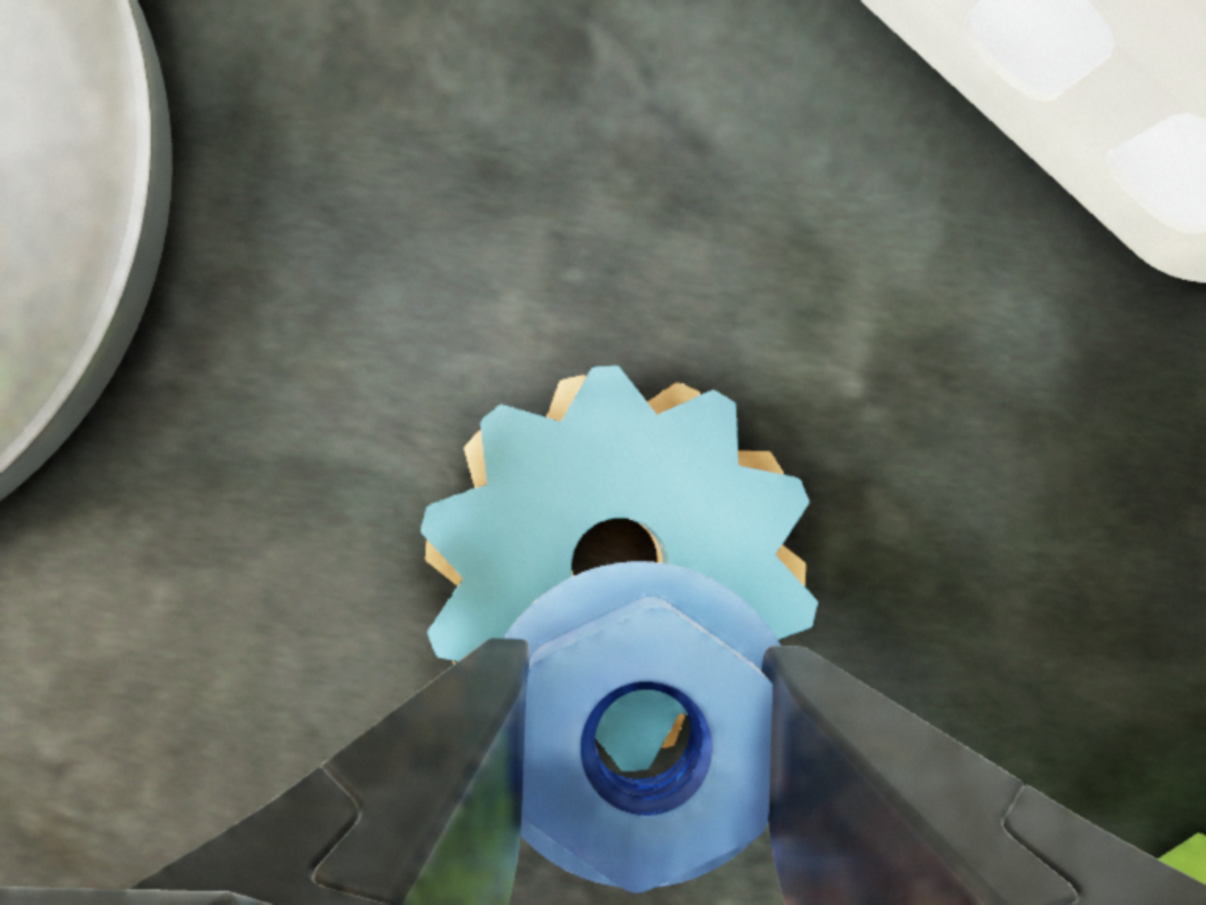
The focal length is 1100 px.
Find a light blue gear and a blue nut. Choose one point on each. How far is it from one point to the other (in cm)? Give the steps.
Light blue gear: pixel (635, 454), depth ~ 14.6 cm
Blue nut: pixel (591, 627), depth ~ 10.9 cm
Gap in the image plane ~ 1.8 cm
Depth gap = 14.6 - 10.9 = 3.7 cm
Straight-line distance = sqrt(gap in the image plane**2 + depth gap**2) = sqrt(1.8**2 + 3.7**2) = 4.1 cm
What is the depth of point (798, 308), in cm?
16.6
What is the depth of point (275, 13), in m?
0.165
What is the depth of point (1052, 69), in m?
0.164
